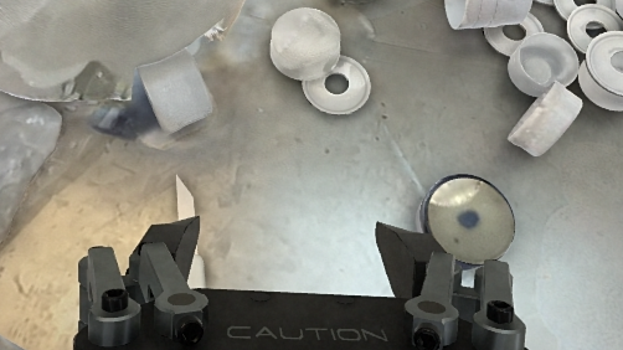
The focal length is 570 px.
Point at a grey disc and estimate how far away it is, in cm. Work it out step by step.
Pixel: (470, 228)
Endpoints: (438, 188), (503, 253)
Apparent span = √((503 - 438)² + (253 - 188)²) = 92 px
True span ≈ 5.7 cm
Depth = focal length · true span / apparent span = 570 · 5.7 / 92 = 35.3 cm
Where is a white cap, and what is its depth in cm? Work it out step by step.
Pixel: (178, 96)
Endpoints: (150, 102), (203, 79)
Apparent span = √((203 - 150)² + (102 - 79)²) = 58 px
True span ≈ 3.9 cm
Depth = focal length · true span / apparent span = 570 · 3.9 / 58 = 38.3 cm
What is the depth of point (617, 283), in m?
0.39
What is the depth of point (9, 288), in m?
0.37
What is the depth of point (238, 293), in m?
0.14
